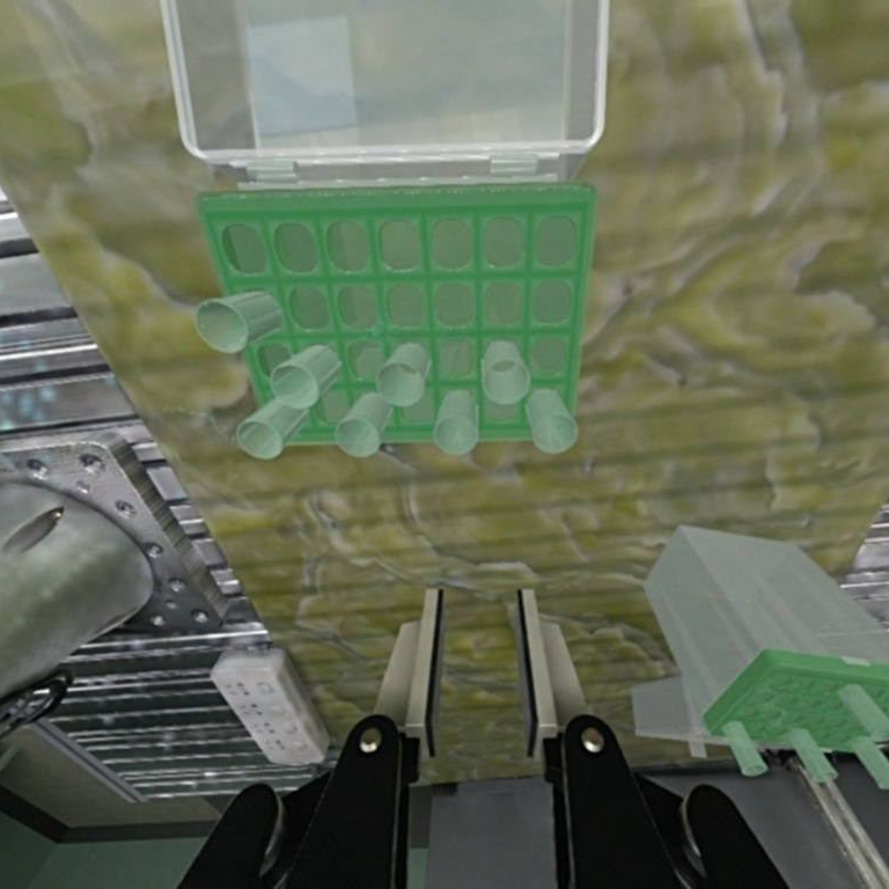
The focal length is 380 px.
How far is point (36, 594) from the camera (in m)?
0.28
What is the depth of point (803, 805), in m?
0.51
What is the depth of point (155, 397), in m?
0.29
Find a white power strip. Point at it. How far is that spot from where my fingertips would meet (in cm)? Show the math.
Where the fingertips would meet: at (480, 611), depth ≈ 11.8 cm
White power strip: at (280, 729), depth ≈ 47.0 cm
Ahead = object depth - fingertip depth = 47.0 - 11.8 = 35.2 cm
Right of the fingertips ≈ -24.2 cm
Down from the fingertips ≈ 29.9 cm
Total distance = √(ahead² + right² + down²) = √(35.2² + (-24.2)² + 29.9²) = 52.1 cm
